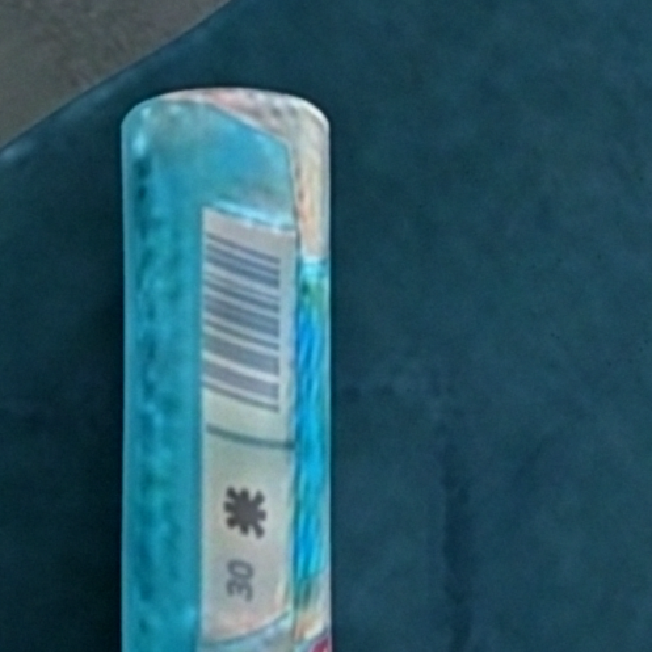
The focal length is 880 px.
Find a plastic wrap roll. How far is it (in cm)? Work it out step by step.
Pixel: (193, 609)
Opposite edges: (123, 495), (328, 493)
Span in pixels = √((328 − 123)² + (495 − 493)²) = 205 px
True span ≈ 4.2 cm
Depth = focal length × true span / span in pixels = 880 × 4.2 / 205 = 18.0 cm
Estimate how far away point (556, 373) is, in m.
0.279
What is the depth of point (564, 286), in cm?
28.4
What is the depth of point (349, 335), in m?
0.252
